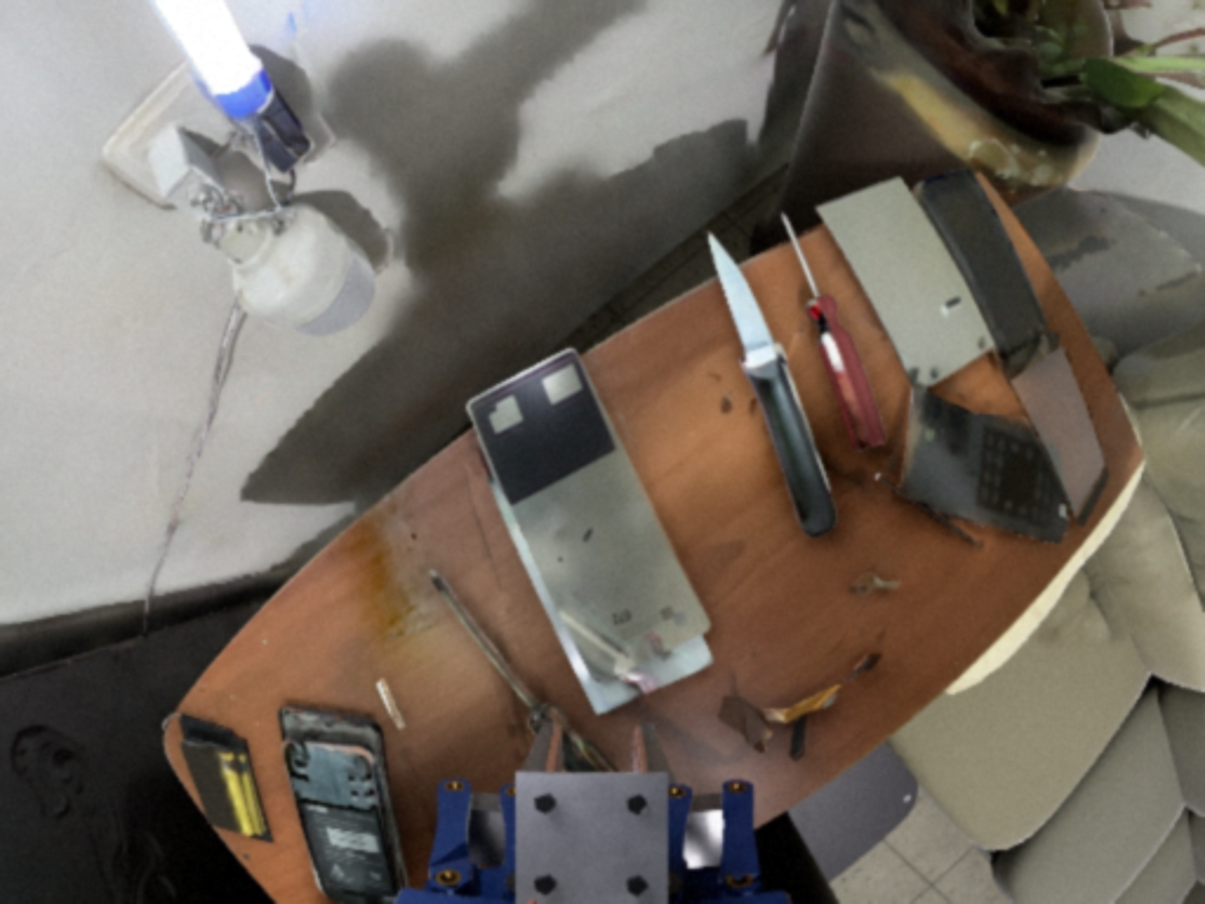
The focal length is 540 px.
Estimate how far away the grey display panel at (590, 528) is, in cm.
27.0
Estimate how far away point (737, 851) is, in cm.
10.4
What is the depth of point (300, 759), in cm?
24.2
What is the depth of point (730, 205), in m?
1.06
